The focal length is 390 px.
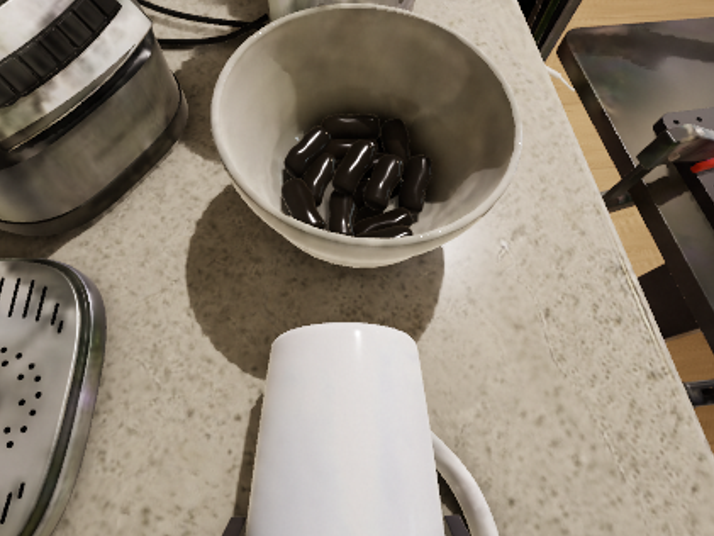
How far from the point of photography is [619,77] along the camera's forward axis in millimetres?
448

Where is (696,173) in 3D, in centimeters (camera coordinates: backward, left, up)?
(-38.2, -30.9, 8.4)

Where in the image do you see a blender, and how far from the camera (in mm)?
(50, 131), 205 mm

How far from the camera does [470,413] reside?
0.22 meters

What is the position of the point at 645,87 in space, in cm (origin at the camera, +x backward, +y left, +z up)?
(-44.4, -30.3, 18.9)

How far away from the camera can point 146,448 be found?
199mm

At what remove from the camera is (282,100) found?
0.821ft

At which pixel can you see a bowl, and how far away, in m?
[285, 55], 0.238 m

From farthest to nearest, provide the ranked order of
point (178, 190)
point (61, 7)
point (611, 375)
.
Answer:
1. point (178, 190)
2. point (611, 375)
3. point (61, 7)

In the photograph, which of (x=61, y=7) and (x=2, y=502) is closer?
(x=2, y=502)

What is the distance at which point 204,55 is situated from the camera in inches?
12.58

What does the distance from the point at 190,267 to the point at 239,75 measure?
4.51 inches

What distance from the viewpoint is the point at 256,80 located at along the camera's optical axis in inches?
9.06

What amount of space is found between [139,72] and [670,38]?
56.2 centimetres

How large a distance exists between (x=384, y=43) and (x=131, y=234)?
0.20m

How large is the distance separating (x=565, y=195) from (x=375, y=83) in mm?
156

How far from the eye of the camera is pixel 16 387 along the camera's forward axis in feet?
0.62

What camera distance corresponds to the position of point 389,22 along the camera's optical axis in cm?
24.1

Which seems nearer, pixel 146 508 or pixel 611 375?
pixel 146 508
